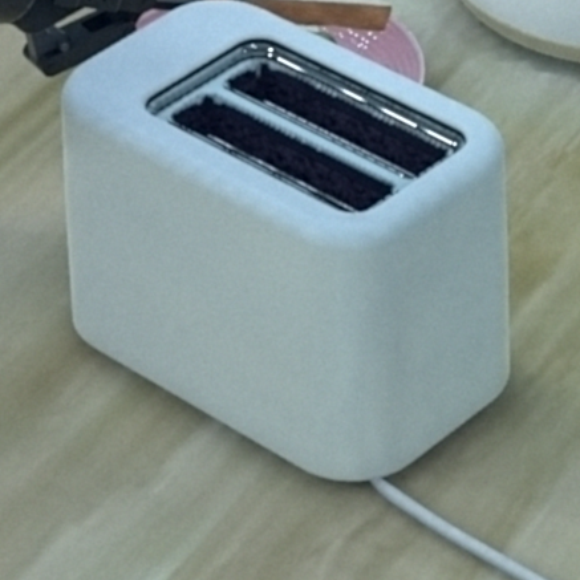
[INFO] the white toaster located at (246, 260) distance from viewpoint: 4.9 ft
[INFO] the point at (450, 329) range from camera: 5.0 ft
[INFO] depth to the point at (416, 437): 5.0 ft
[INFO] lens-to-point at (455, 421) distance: 5.1 ft
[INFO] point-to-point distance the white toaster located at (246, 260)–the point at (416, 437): 0.4 ft
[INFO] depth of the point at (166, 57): 5.1 ft
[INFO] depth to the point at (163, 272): 5.0 ft
